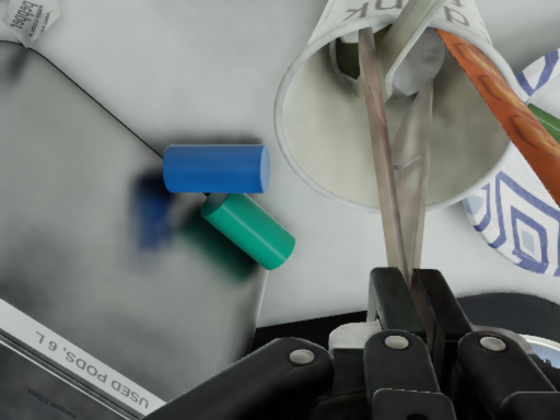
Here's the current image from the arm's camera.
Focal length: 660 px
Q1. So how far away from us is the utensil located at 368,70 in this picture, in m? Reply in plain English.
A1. 0.217 m, roughly.

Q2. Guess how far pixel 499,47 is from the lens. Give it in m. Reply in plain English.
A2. Close to 0.337 m.

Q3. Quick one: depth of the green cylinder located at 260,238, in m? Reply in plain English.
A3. That's 0.420 m.

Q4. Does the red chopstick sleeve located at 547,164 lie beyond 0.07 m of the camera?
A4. yes

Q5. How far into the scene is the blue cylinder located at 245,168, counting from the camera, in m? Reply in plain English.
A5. Estimated at 0.383 m.

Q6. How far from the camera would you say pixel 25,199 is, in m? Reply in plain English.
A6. It's roughly 0.328 m from the lens.

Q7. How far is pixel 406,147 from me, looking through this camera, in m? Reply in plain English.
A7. It's 0.245 m away.

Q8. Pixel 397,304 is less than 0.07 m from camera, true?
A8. no

